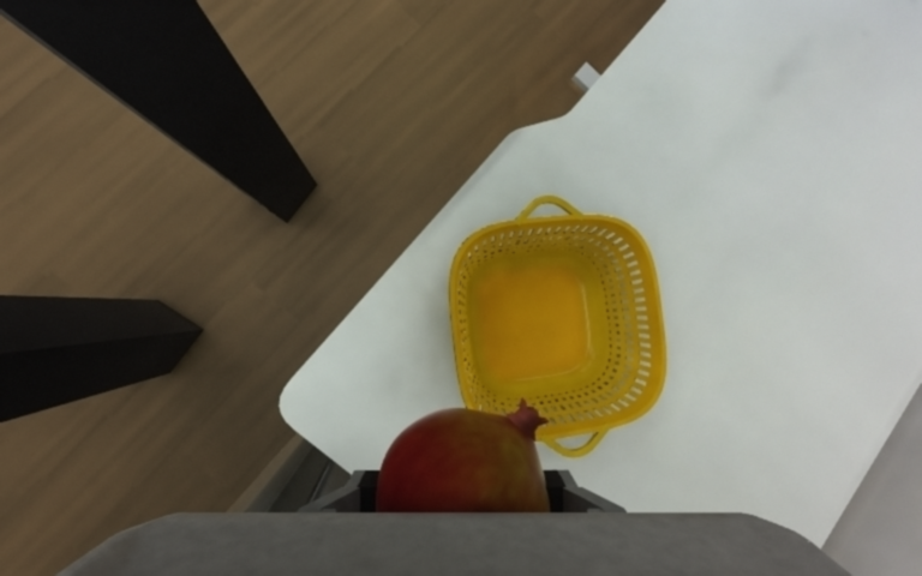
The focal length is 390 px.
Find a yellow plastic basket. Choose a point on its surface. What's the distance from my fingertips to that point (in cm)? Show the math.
Where the fingertips would meet: at (461, 484), depth ~ 17.4 cm
Yellow plastic basket: at (540, 336), depth ~ 42.6 cm
Ahead = object depth - fingertip depth = 42.6 - 17.4 = 25.2 cm
Right of the fingertips ~ 8.7 cm
Down from the fingertips ~ -3.5 cm
Total distance = sqrt(ahead**2 + right**2 + down**2) = sqrt(25.2**2 + 8.7**2 + (-3.5)**2) = 26.9 cm
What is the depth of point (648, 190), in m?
0.457
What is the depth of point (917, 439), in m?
0.480
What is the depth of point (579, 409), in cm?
37.7
